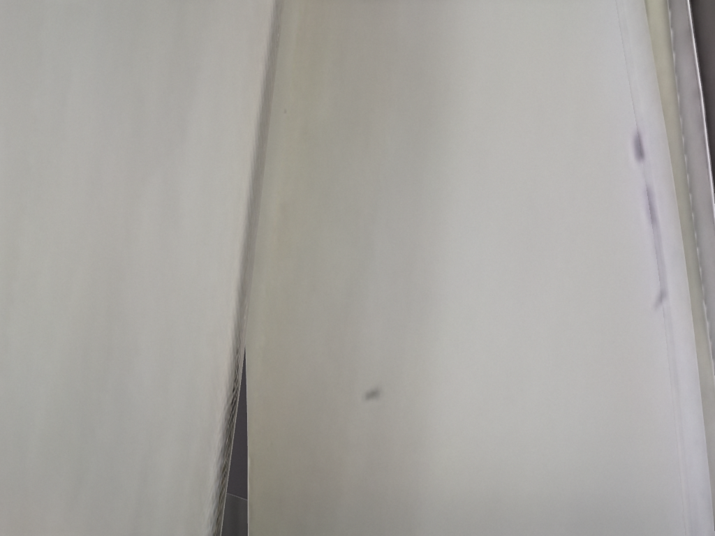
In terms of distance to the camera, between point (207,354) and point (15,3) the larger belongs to point (207,354).
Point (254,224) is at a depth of 50.1 cm.
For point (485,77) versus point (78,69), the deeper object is point (485,77).
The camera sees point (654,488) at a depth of 46.5 cm.
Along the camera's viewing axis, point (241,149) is 47.2 cm out.
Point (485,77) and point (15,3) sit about 15.8 cm from each other.
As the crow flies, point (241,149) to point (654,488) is 14.0 cm.
